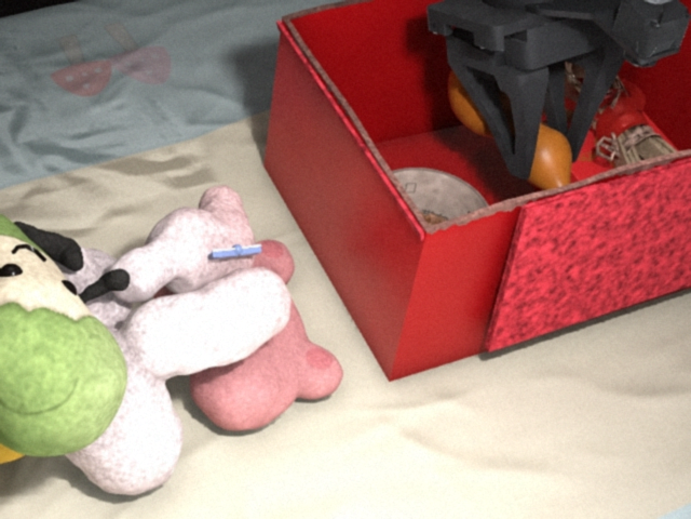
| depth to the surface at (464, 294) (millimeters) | 685 |
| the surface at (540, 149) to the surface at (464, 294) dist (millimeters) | 102 |
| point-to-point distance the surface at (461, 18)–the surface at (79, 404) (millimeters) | 282 |
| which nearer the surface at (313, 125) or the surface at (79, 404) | surface at (79, 404) |
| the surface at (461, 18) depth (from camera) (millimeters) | 679 |
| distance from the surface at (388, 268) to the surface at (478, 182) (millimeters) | 173 |
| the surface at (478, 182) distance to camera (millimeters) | 831 |
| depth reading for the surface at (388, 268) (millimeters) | 679 |
